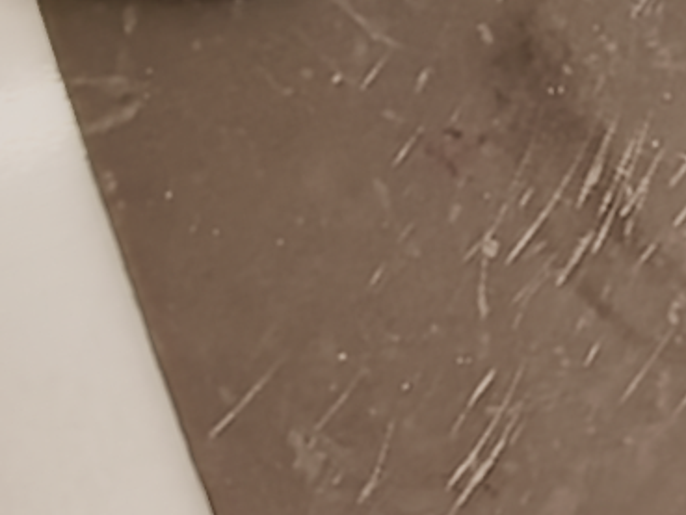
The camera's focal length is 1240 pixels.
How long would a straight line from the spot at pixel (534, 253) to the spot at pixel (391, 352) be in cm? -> 3.7 cm
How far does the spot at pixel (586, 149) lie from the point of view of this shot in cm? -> 25.9 cm
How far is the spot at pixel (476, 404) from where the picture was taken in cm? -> 26.4 cm
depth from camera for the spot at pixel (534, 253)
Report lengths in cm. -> 26.1 cm
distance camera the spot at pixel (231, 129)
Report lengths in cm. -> 27.2 cm
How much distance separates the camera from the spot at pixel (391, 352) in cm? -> 26.7 cm
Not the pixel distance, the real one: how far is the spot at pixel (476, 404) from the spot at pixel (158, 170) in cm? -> 8.6 cm
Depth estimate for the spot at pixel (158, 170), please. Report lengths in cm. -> 27.5 cm
